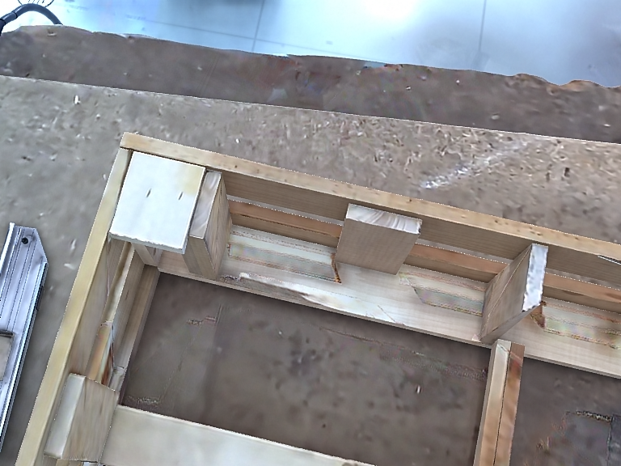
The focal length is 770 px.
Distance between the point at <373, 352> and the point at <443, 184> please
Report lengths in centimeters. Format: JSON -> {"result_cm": 25.5}
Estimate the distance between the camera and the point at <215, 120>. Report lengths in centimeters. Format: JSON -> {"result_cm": 107.6}
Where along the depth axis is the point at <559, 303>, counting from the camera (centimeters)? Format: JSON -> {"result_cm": 96.9}
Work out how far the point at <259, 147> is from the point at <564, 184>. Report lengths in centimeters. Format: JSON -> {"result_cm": 42.8}
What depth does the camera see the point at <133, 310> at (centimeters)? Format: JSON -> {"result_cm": 94.7}
